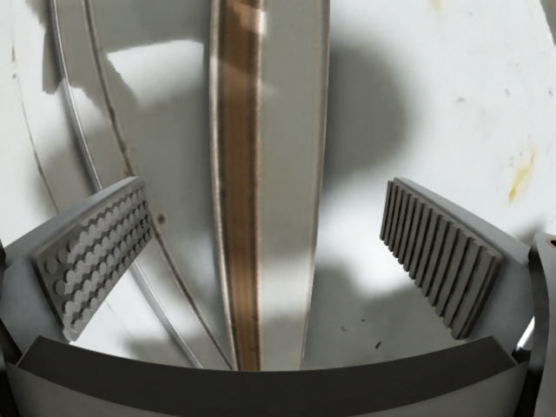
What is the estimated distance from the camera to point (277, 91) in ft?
0.335

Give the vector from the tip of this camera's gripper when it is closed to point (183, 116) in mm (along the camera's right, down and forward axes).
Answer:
(-42, -41, 21)

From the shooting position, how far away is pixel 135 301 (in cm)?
16.1

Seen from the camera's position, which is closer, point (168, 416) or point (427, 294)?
point (168, 416)

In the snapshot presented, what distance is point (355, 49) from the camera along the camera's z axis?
0.374ft

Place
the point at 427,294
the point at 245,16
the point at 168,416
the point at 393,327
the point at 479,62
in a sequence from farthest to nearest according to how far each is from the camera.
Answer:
the point at 393,327 → the point at 479,62 → the point at 245,16 → the point at 427,294 → the point at 168,416

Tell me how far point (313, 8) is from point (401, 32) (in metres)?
0.054

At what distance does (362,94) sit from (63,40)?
0.558 ft

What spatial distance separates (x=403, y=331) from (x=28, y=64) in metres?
0.321

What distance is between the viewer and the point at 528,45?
10.6 cm

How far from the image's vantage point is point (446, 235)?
56 millimetres

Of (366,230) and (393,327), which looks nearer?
(366,230)

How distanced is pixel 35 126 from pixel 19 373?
17.6 cm

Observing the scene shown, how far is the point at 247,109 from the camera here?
106 millimetres

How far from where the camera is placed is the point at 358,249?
152 millimetres

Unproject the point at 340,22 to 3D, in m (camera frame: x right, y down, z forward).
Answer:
(0.030, -0.090, 0.109)

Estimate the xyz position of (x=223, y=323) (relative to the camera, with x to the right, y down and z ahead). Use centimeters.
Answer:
(-3.6, 7.6, 16.9)

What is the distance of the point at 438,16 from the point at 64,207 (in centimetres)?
24.7

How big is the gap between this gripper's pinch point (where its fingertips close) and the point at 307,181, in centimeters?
2.2

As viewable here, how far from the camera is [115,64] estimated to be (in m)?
0.111

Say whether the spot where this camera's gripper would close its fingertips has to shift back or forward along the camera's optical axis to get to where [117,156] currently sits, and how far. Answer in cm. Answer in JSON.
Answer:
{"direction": "forward", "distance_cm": 2.6}

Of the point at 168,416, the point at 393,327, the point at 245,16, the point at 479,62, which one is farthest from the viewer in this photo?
the point at 393,327

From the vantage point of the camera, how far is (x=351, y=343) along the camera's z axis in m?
0.180

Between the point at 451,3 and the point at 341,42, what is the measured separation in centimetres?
7.7

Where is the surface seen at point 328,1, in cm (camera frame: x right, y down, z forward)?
(2.1, -8.5, 8.9)

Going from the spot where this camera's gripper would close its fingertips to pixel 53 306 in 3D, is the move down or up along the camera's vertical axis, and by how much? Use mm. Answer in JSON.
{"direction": "down", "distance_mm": 23}

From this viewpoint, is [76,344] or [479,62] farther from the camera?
[76,344]
